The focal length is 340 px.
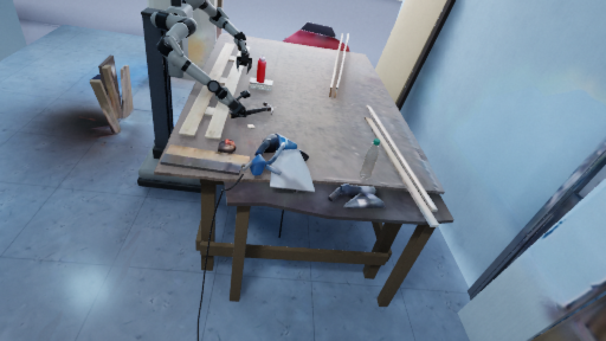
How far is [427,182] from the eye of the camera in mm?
1757

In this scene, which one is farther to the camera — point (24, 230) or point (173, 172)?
point (24, 230)

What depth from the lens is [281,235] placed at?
2442mm

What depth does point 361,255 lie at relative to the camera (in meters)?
2.063

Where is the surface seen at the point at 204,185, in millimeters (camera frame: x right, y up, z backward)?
(-489, -73, -1681)

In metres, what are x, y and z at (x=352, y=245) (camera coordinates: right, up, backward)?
(0.359, -0.549, -2.482)

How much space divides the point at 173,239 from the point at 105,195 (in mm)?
651

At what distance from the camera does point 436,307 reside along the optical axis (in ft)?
7.206

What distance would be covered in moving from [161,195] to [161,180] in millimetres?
133

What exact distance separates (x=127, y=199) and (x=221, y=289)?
3.344ft

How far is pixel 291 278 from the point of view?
2.171m

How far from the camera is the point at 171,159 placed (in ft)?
5.040

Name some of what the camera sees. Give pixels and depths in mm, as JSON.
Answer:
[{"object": "wooden plank", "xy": [172, 148], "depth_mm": 1606}, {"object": "light pine board", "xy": [218, 113], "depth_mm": 1912}, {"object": "thin white strip", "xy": [426, 197], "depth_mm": 1643}]

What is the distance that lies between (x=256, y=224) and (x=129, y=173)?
109.7cm

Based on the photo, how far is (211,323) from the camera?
185.7cm

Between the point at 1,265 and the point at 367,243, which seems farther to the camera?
the point at 367,243

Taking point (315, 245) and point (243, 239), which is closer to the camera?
point (243, 239)

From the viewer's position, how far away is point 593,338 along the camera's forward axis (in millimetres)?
1428
